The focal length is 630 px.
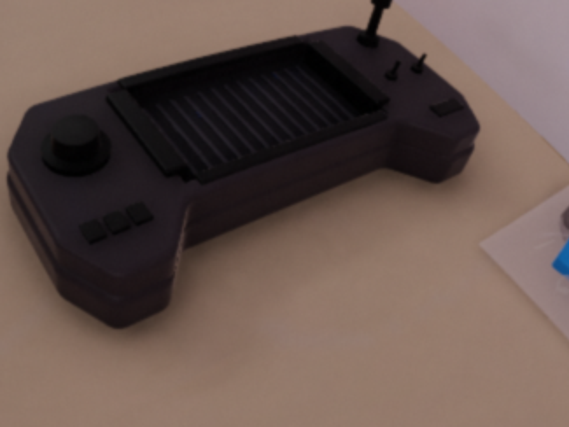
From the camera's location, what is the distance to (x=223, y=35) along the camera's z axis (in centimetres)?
36.5

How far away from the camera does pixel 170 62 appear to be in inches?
13.27

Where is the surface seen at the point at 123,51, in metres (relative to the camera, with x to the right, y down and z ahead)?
(-0.089, -0.091, 0.336)

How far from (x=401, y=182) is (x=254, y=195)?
3.52 inches

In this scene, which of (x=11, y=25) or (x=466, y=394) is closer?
(x=466, y=394)

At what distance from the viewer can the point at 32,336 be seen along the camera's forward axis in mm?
210

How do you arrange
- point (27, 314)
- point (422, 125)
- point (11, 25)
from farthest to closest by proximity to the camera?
point (11, 25) > point (422, 125) > point (27, 314)

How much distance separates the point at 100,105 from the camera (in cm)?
25.1

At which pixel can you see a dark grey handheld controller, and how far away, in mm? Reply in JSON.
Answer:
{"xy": [139, 210], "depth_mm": 214}

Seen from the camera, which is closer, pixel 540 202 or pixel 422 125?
pixel 422 125

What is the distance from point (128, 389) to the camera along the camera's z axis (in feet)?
0.674

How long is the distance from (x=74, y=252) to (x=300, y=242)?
101mm

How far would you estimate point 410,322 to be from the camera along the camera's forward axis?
0.821 ft

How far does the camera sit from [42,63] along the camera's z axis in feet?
1.038

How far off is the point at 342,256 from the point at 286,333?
0.048 metres

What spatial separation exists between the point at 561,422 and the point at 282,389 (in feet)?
0.385

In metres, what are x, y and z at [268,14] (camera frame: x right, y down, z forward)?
(-0.009, -0.128, 0.393)

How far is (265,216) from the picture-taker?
0.268 m
